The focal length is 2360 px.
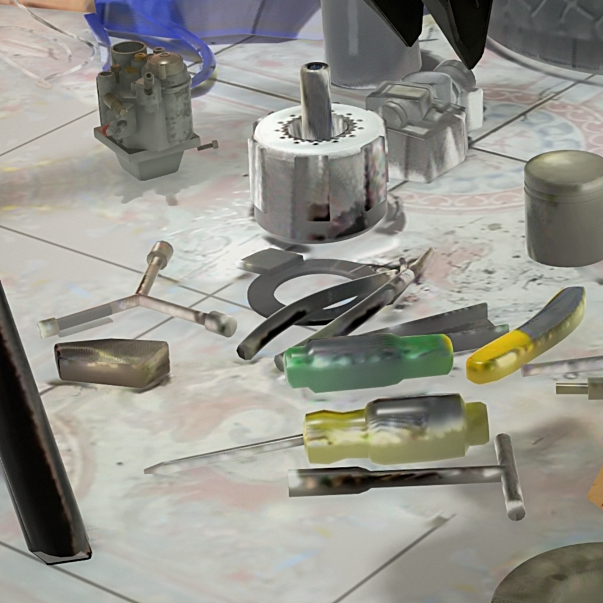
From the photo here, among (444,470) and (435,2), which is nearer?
(435,2)

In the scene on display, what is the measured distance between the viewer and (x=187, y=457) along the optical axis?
1.365 m

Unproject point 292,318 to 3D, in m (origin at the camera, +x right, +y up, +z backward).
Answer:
(-0.006, -0.011, -1.510)

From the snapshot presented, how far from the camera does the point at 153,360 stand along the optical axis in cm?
146.0

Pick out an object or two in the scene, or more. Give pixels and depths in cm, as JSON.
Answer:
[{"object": "grey carburetor", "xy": [143, 129], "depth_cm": 171.3}, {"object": "small dark brown block", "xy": [108, 354], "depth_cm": 146.4}, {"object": "silver cylindrical machine component", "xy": [335, 188], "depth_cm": 160.7}]

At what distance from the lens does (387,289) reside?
152.9 centimetres

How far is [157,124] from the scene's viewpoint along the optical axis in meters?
1.709

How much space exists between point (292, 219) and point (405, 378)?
0.217 m

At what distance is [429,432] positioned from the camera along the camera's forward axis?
1342mm

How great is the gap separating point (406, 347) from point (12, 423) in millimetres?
282

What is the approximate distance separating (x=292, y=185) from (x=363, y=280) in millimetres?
102

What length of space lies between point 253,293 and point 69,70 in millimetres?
455

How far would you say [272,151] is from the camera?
1608 mm

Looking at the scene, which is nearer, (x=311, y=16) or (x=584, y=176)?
(x=584, y=176)

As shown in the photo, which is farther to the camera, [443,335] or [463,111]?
[463,111]

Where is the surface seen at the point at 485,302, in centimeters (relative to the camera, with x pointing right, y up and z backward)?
(11.7, -0.1, -150.7)

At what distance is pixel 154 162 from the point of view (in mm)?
1737

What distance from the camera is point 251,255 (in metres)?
1.605
